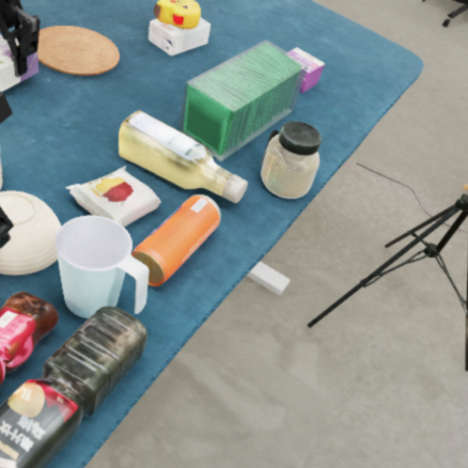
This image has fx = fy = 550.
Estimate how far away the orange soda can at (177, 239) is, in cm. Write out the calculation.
Physical size ~ 5.7 cm
Endpoints: (161, 223), (192, 254)
Apparent size = sqrt((192 - 161)**2 + (254 - 223)**2) = 44 px
Distance = focal length * physical size / apparent size = 550 * 5.7 / 44 = 71.2 cm
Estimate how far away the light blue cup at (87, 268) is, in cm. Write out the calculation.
Physical size ~ 8.8 cm
Endpoints: (59, 273), (137, 260)
Apparent size = sqrt((137 - 59)**2 + (273 - 260)**2) = 79 px
Distance = focal length * physical size / apparent size = 550 * 8.8 / 79 = 61.3 cm
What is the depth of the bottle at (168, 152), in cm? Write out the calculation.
Physical size ~ 17.7 cm
Endpoints: (120, 128), (226, 182)
Apparent size = sqrt((226 - 120)**2 + (182 - 128)**2) = 119 px
Distance = focal length * physical size / apparent size = 550 * 17.7 / 119 = 81.8 cm
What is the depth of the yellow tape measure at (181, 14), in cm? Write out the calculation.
Physical size ~ 9.0 cm
Endpoints: (154, 14), (200, 14)
Apparent size = 200 - 154 = 46 px
Distance = focal length * physical size / apparent size = 550 * 9.0 / 46 = 107.6 cm
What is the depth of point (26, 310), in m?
0.586
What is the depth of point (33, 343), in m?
0.586
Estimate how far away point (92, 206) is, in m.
0.738
